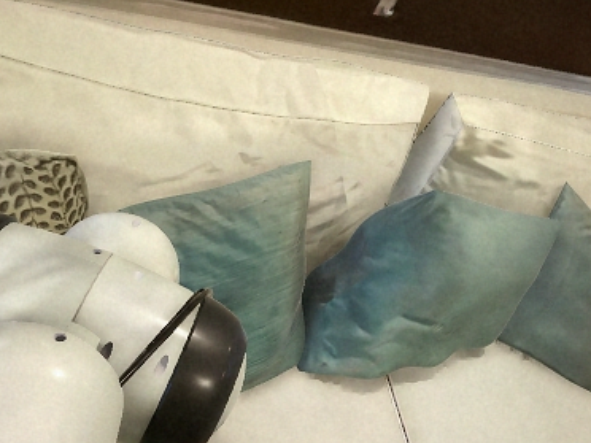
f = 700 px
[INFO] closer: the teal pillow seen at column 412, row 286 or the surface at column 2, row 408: The surface at column 2, row 408
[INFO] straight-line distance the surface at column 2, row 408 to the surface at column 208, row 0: 94.1 in
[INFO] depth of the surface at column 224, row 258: 44.4 in
